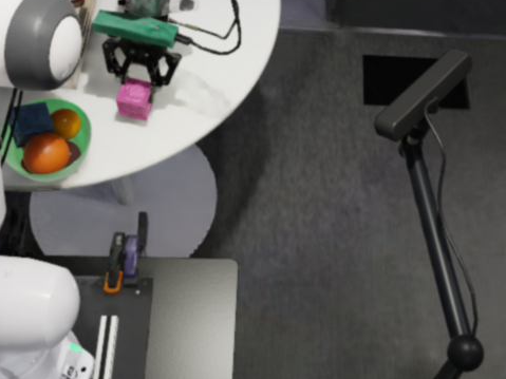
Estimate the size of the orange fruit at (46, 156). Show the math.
Real size: about 6.9 cm
Opposite edges: (46, 133), (46, 174)
Size in pixels = 174 - 133 = 41 px
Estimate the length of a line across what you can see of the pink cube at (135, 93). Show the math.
Real size: about 7.1 cm
Opposite edges: (131, 116), (139, 80)
Size in pixels = sqrt((139 - 131)^2 + (116 - 80)^2) = 37 px
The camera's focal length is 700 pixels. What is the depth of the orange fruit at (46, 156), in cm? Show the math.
Depth = focal length * real size / size in pixels = 700 * 6.9 / 41 = 117.8 cm
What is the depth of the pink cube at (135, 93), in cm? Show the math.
Depth = focal length * real size / size in pixels = 700 * 7.1 / 37 = 134.3 cm
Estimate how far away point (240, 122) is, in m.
2.59
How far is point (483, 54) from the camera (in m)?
2.92
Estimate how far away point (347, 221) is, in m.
2.44
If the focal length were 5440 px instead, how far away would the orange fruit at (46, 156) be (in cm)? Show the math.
Depth = focal length * real size / size in pixels = 5440 * 6.9 / 41 = 915.5 cm
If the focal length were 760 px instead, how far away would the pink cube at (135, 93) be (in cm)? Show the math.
Depth = focal length * real size / size in pixels = 760 * 7.1 / 37 = 145.8 cm
